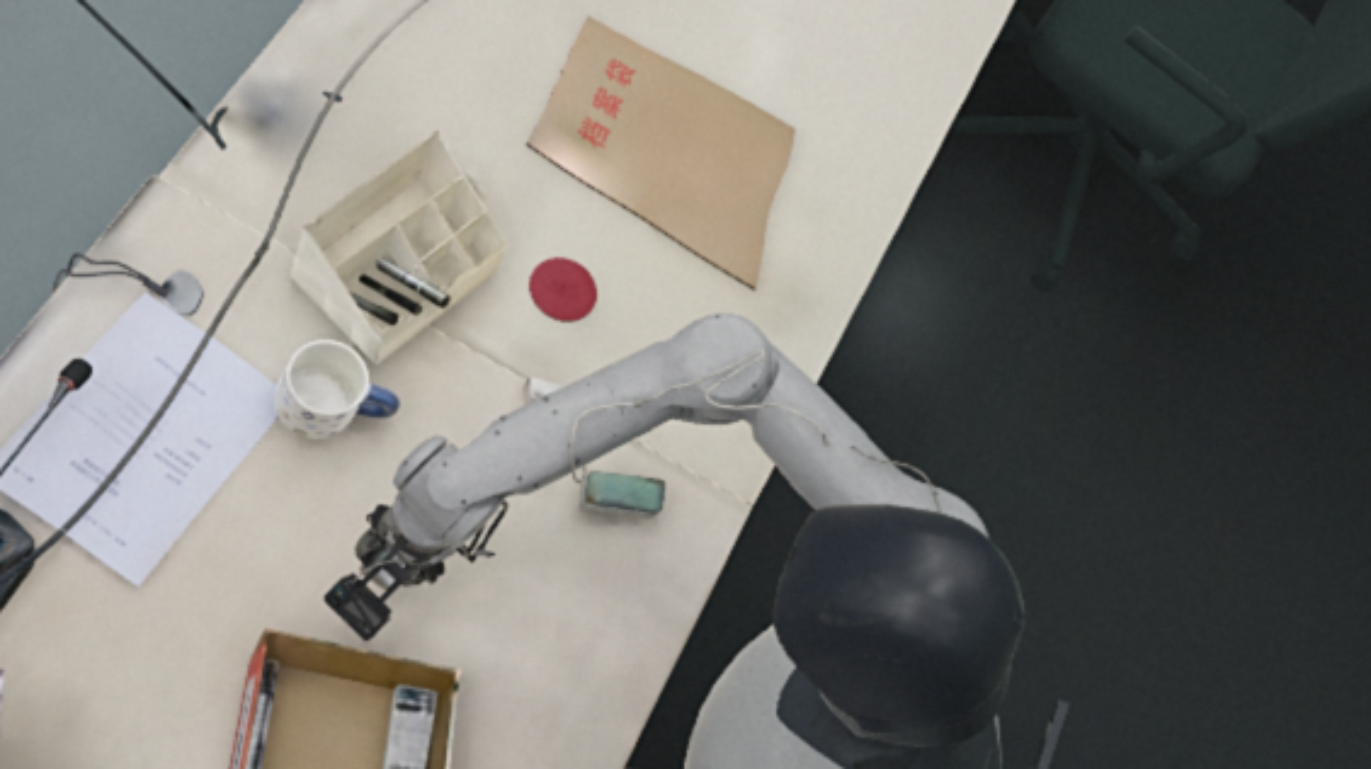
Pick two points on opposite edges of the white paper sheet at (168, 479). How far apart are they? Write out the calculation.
Real size: about 29.2 cm
Opposite edges: (106, 564), (252, 367)
Size in the image = sqrt((252 - 106)^2 + (564 - 367)^2) = 245 px
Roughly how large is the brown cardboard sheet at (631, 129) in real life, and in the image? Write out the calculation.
Real size: about 34.1 cm
Opposite edges: (555, 87), (771, 207)
Size in the image = sqrt((771 - 555)^2 + (207 - 87)^2) = 247 px
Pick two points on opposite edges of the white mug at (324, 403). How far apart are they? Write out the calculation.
Real size: about 11.2 cm
Opposite edges: (296, 432), (364, 364)
Size in the image = sqrt((364 - 296)^2 + (432 - 364)^2) = 96 px
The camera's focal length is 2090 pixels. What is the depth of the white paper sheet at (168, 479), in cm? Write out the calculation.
Depth = focal length * real size / size in the image = 2090 * 29.2 / 245 = 249.1 cm
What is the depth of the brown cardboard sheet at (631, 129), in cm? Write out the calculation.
Depth = focal length * real size / size in the image = 2090 * 34.1 / 247 = 288.5 cm
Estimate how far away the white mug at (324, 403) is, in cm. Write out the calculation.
Depth = focal length * real size / size in the image = 2090 * 11.2 / 96 = 243.8 cm
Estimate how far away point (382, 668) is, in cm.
233.9
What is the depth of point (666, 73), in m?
2.938
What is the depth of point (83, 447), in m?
2.369
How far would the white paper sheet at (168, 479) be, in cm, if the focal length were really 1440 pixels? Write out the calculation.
Depth = focal length * real size / size in the image = 1440 * 29.2 / 245 = 171.6 cm
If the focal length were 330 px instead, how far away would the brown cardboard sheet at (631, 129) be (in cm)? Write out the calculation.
Depth = focal length * real size / size in the image = 330 * 34.1 / 247 = 45.6 cm
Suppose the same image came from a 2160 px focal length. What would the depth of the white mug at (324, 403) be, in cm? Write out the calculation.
Depth = focal length * real size / size in the image = 2160 * 11.2 / 96 = 252.0 cm
